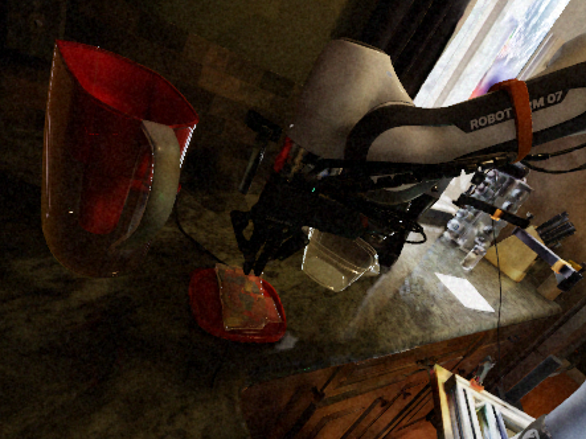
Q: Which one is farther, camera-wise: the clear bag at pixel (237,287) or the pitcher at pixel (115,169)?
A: The clear bag.
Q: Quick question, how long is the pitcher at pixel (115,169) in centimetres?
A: 30.2 cm.
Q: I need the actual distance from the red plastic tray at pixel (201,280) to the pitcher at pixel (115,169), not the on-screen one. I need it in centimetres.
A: 23.2 cm.
